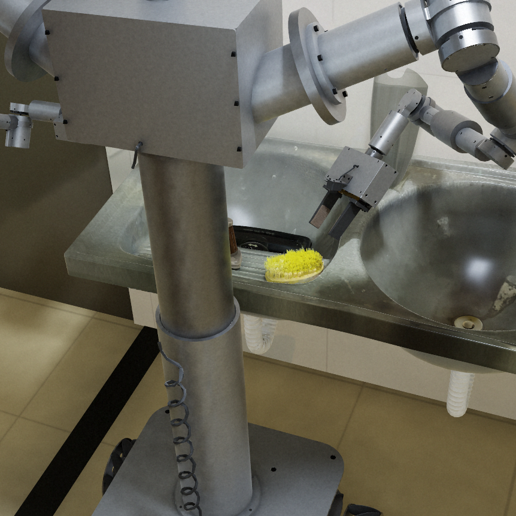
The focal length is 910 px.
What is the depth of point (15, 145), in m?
2.046
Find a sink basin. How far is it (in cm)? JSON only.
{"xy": [485, 232], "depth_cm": 203.2}
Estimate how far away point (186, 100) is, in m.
1.278
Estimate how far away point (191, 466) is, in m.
1.877
